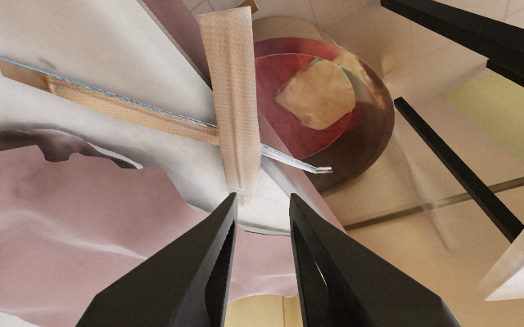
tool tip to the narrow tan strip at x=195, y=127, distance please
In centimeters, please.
5.5 cm
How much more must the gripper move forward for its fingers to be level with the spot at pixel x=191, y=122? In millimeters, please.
9 mm
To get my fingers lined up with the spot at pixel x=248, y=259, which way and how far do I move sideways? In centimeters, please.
Left 1.4 cm
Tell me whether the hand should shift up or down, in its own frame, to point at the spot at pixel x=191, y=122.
Up
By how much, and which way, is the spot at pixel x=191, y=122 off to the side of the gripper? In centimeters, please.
Left 3.6 cm
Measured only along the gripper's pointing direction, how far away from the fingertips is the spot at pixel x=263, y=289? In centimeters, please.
5.1 cm
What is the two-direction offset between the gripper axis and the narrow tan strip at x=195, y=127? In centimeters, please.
Left 3.5 cm, then up 4.1 cm
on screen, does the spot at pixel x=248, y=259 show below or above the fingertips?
Below
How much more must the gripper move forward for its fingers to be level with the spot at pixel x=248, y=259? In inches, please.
1.2 in
